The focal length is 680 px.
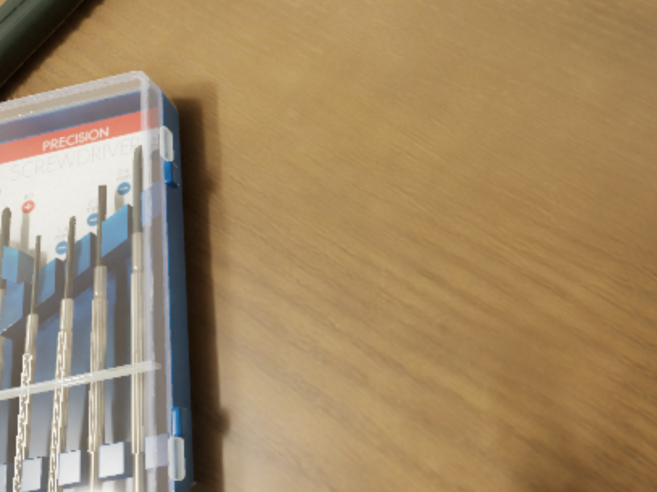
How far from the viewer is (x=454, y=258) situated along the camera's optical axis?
0.173 metres

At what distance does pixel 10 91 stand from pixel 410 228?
0.143m

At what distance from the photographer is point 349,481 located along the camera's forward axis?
0.160 metres

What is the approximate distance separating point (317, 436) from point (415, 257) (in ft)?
0.169

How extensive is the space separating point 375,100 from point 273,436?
9.7 centimetres

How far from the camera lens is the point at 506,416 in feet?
0.511

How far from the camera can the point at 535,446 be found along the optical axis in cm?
15.2

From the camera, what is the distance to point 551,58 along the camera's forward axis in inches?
7.39

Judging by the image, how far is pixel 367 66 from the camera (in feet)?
0.664

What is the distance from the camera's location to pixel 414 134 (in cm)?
19.0

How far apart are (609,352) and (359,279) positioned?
0.213ft

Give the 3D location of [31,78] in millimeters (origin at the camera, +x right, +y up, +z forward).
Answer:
(-96, 55, 234)

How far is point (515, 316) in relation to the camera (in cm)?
16.4

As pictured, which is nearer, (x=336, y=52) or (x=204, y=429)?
(x=204, y=429)

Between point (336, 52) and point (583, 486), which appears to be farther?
point (336, 52)

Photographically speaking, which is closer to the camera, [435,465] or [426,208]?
[435,465]

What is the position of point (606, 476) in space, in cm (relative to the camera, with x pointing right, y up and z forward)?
(6.2, -5.2, 14.5)
